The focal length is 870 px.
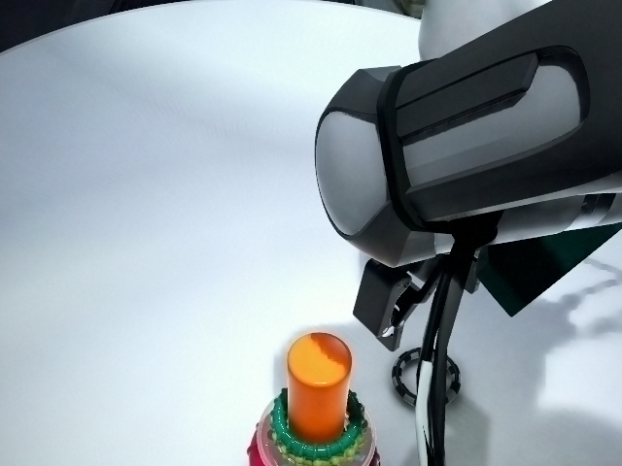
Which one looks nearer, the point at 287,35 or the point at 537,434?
the point at 537,434

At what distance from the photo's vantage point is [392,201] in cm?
36.7

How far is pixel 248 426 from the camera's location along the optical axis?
2.351 feet

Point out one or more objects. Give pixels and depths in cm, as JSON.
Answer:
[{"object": "green ring", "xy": [280, 407], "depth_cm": 58.9}]

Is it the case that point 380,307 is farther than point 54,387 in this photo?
No

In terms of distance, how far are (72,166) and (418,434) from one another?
64.3 cm

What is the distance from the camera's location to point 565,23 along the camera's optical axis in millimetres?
255

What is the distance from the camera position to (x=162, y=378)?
74.6 cm

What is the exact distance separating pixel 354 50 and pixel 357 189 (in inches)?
27.76

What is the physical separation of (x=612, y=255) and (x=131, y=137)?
51.9cm

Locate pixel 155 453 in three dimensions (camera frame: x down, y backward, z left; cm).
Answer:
(17.8, -69.9, 12.5)

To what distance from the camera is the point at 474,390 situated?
2.442ft

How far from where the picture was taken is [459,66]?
308 mm

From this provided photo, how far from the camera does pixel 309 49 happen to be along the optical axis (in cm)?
106.3

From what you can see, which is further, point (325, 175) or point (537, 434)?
point (537, 434)

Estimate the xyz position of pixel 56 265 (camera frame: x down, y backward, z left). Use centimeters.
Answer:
(3.1, -82.7, 24.1)

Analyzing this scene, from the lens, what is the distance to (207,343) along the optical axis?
0.771 m

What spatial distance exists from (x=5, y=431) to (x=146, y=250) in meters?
0.215
